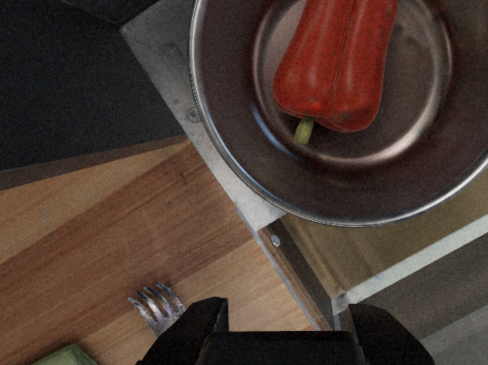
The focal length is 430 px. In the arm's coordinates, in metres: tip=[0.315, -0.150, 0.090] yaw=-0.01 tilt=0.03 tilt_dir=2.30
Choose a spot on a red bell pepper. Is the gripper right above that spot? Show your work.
Red bell pepper: at (337, 80)
Spot straight below the gripper: (299, 214)
Offset right in the picture ≈ 0.016 m
Offset up in the picture ≈ 0.083 m
Picture right, in the arm's axes = (cos(yaw), sin(yaw)) = (cos(-0.01), sin(-0.01)) = (1.000, -0.010)
Picture up, in the arm's axes = (-sin(yaw), cos(yaw)) = (0.010, 1.000)
Move = offset right · picture right + offset up · picture up = 0.016 · (1.000, -0.010) + 0.083 · (0.010, 1.000) = (0.017, 0.083) m
Goal = tip + move = (0.315, -0.150) + (0.017, 0.083) = (0.332, -0.067) m
Length of the move = √(0.017² + 0.083²) = 0.085 m
Lined up (within 0.02 m)? 0.085 ≥ 0.02, so no
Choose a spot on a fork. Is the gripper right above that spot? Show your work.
Fork: at (164, 320)
Spot straight below the gripper: (299, 214)
Offset right in the picture ≈ -0.074 m
Offset up in the picture ≈ -0.043 m
Picture right, in the arm's axes = (cos(yaw), sin(yaw)) = (cos(-0.01), sin(-0.01)) = (1.000, -0.010)
Picture up, in the arm's axes = (-sin(yaw), cos(yaw)) = (0.010, 1.000)
Move = offset right · picture right + offset up · picture up = -0.074 · (1.000, -0.010) + (-0.043) · (0.010, 1.000) = (-0.074, -0.042) m
Goal = tip + move = (0.315, -0.150) + (-0.074, -0.042) = (0.241, -0.192) m
Length of the move = √((-0.074)² + (-0.042)²) = 0.085 m
Lined up (within 0.02 m)? 0.085 ≥ 0.02, so no
